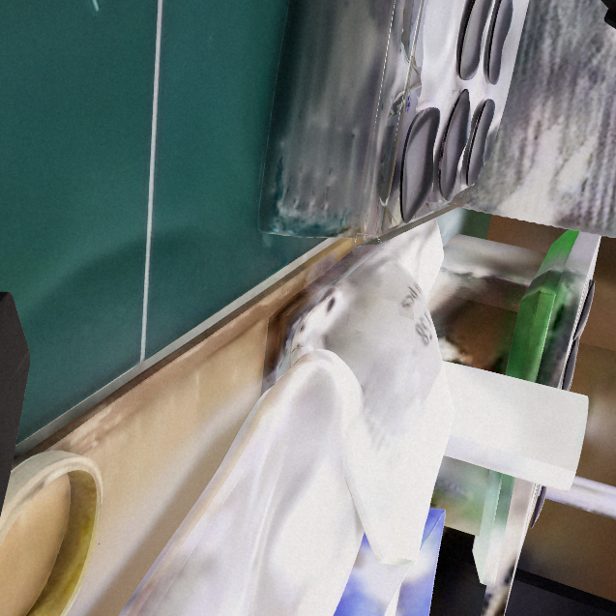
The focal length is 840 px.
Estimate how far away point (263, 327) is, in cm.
58.5
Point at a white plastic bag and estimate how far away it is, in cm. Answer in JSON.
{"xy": [385, 398], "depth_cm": 62.1}
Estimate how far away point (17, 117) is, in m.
0.320
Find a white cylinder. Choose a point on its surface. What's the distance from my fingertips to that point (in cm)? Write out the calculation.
Where the fingertips would meet: at (323, 322), depth: about 12.4 cm
White cylinder: at (527, 449), depth: about 86.1 cm
Ahead = object depth - fingertip depth = 86.1 - 12.4 = 73.7 cm
Right of the fingertips: about 21.6 cm
Down from the fingertips: about 19.2 cm
Distance = sqrt(ahead^2 + right^2 + down^2) = sqrt(73.7^2 + 21.6^2 + 19.2^2) = 79.2 cm
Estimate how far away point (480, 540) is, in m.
1.056
